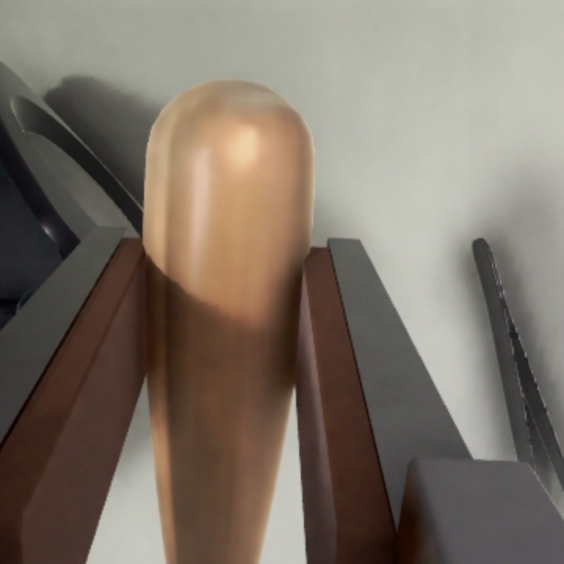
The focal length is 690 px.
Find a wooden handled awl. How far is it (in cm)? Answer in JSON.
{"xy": [218, 383], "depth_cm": 7.2}
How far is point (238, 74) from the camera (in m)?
0.17
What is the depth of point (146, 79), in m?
0.17
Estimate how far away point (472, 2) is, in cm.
16.8
